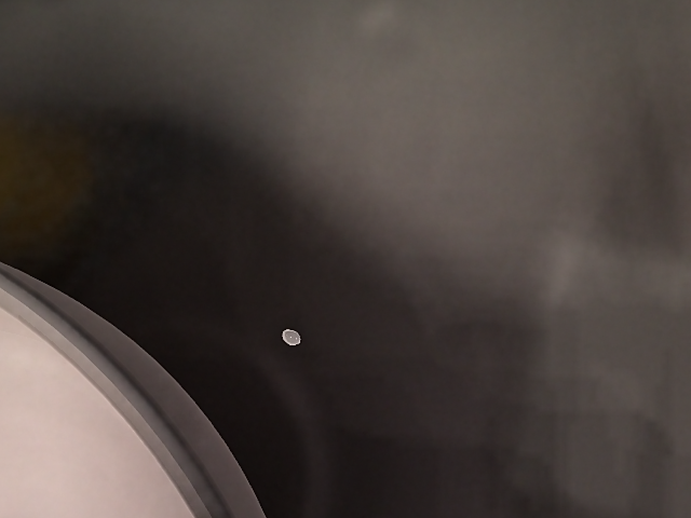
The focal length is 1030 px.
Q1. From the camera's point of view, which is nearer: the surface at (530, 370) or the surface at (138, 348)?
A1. The surface at (138, 348).

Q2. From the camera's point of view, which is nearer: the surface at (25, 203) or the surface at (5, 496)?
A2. The surface at (5, 496).

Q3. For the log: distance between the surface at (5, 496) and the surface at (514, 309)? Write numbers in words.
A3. Eighty-one millimetres.

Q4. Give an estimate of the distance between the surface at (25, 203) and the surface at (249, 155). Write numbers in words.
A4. Forty-two millimetres.

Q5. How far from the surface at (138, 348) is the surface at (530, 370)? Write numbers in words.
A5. Sixty-seven millimetres.

